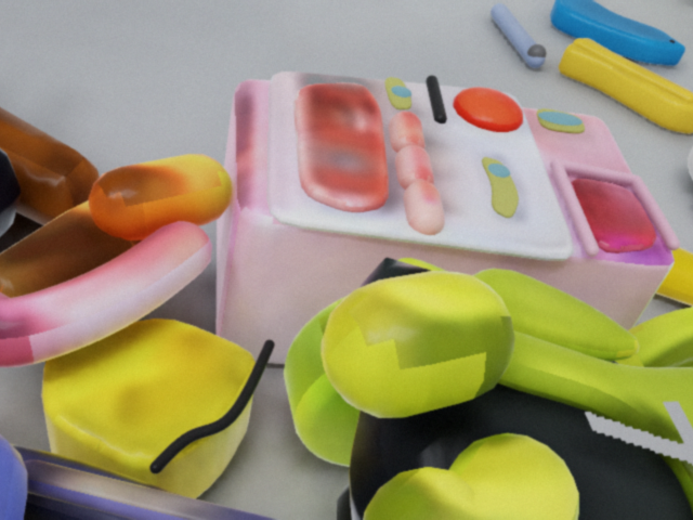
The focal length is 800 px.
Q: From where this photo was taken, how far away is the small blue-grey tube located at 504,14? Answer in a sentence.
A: The camera sees the small blue-grey tube located at 504,14 at a depth of 403mm.
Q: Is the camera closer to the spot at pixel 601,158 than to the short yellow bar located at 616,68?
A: yes
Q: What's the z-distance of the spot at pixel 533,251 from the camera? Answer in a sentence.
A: Measured from the camera, the spot at pixel 533,251 is 186mm away.
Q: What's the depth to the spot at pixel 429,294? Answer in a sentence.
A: Relative to the camera, the spot at pixel 429,294 sits at a depth of 104mm.
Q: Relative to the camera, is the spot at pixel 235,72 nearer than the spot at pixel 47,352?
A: no
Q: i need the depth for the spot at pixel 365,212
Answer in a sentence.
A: The z-distance from the camera to the spot at pixel 365,212 is 183mm.
